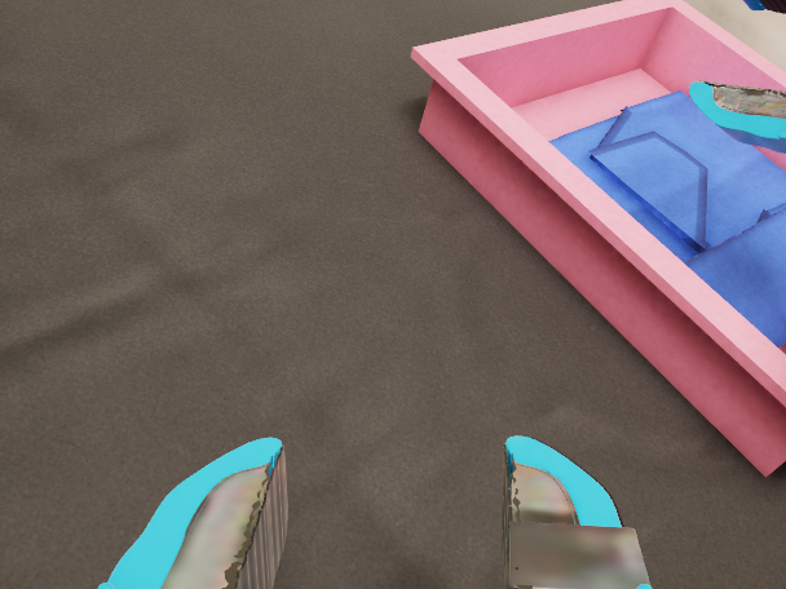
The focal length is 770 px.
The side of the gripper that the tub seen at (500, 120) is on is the right.
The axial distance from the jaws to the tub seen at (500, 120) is 340 millimetres.
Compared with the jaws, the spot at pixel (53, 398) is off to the left.
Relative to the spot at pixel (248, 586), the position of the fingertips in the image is higher.
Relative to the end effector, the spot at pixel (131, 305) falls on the left.
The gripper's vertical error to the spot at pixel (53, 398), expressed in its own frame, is 68 millimetres down.
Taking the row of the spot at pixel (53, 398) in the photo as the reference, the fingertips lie below it.
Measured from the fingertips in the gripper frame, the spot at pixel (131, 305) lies 149 millimetres left, 41 millimetres down and 231 millimetres forward.
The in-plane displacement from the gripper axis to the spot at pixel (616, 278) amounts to 129 millimetres right and 45 millimetres down.
